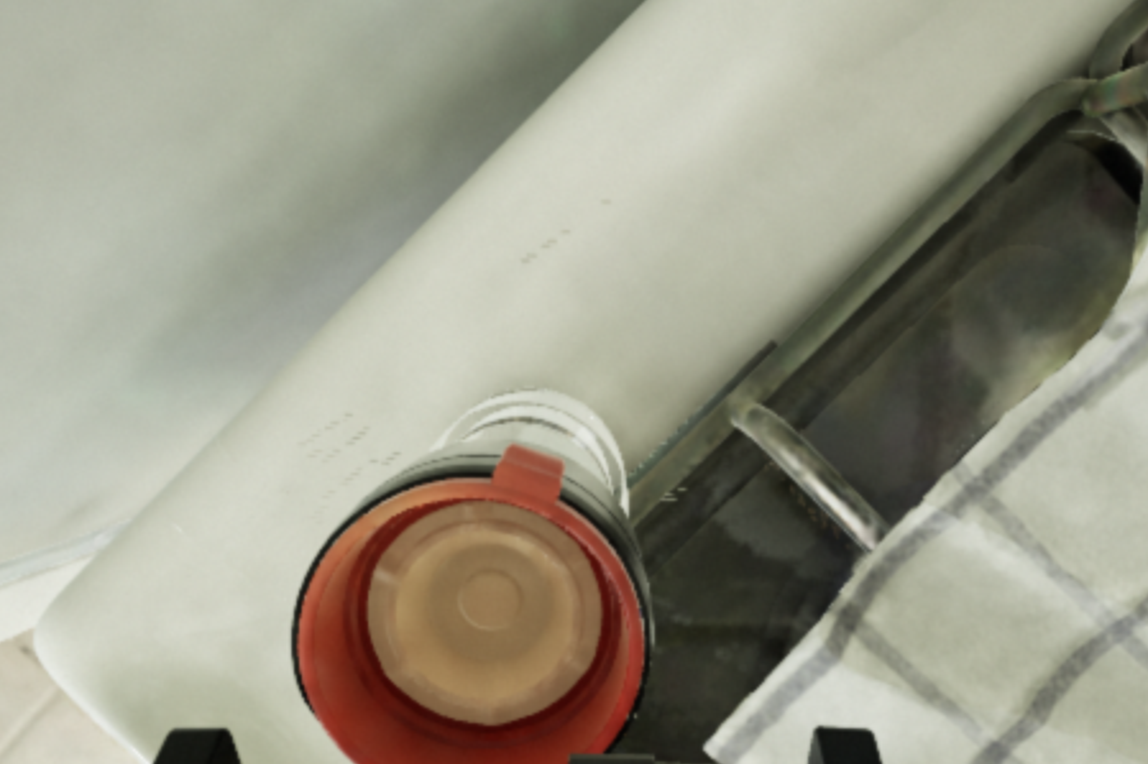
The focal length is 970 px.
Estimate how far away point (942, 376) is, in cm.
24.7
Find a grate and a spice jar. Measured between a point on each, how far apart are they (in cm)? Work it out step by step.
Grate: pixel (1126, 121), depth ≈ 21.2 cm
Spice jar: pixel (499, 558), depth ≈ 12.7 cm
Difference across the image ≈ 15.5 cm
Depth difference = 21.2 − 12.7 = 8.5 cm
Total distance = √(difference across the image² + depth difference²) = √(15.5² + 8.5²) = 17.7 cm
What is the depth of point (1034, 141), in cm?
21.8
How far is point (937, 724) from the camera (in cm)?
18.4
